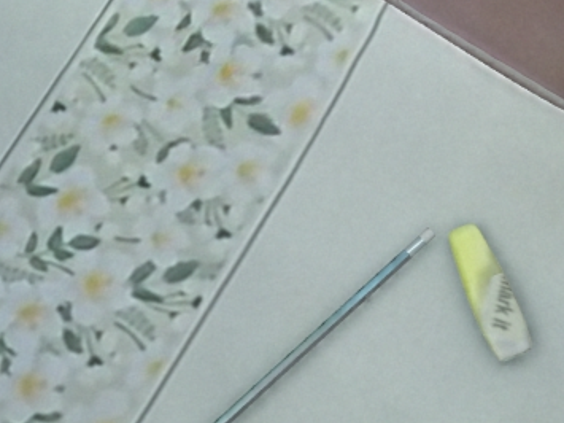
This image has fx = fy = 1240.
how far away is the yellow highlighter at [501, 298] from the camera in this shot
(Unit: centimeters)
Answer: 70.6
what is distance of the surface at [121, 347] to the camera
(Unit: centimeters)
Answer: 73.3
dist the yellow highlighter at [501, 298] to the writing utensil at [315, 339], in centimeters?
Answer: 11.0
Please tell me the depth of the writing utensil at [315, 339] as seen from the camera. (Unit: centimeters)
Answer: 71.6
